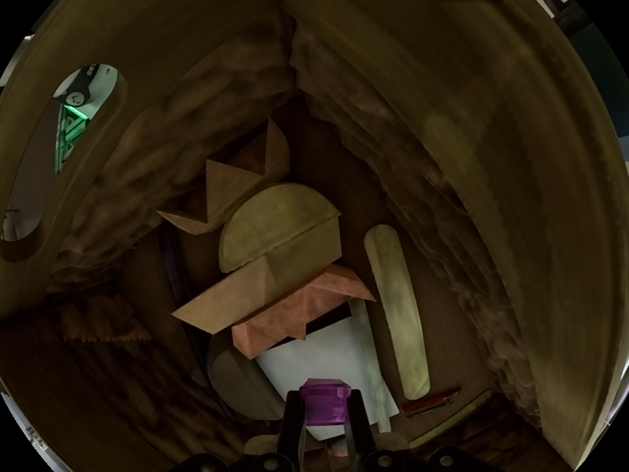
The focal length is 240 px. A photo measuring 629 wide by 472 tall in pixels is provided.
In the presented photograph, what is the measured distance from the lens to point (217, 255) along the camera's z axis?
0.417 ft

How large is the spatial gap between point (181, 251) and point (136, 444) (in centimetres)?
11.6

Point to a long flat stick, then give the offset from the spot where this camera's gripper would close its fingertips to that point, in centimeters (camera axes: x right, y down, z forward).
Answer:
(379, 241), offset (3.0, -7.5, 3.1)

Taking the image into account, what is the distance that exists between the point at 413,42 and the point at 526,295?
69mm

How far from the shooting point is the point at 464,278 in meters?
0.09

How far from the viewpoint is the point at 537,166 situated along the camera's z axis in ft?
0.09

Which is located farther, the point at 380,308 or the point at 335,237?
the point at 380,308

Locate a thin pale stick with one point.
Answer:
[367, 334]

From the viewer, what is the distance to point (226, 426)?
0.417 feet

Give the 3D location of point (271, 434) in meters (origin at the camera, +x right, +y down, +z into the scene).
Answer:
(-0.029, 0.131, 0.120)

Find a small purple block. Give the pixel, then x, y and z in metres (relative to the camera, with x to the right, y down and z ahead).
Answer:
[317,400], at (0.001, 0.067, 0.083)

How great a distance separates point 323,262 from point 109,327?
139 mm

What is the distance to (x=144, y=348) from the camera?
0.400 ft

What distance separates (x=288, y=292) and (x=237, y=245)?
0.03 meters

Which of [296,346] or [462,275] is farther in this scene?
[296,346]

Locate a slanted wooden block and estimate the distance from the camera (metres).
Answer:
(244, 284), 0.105 metres

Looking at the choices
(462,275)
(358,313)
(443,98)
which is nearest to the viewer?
(443,98)

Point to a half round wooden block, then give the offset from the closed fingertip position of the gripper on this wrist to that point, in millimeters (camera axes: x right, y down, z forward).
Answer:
[252, 228], offset (-31, -81, 9)

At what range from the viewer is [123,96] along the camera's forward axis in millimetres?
44

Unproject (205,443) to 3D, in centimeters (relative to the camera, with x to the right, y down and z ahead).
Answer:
(-6.9, 13.1, 10.2)

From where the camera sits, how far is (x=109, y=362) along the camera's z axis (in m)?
0.09

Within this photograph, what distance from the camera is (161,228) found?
126mm

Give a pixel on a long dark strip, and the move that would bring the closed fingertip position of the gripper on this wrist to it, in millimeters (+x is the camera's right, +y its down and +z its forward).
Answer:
(178,279), offset (-81, -53, 28)
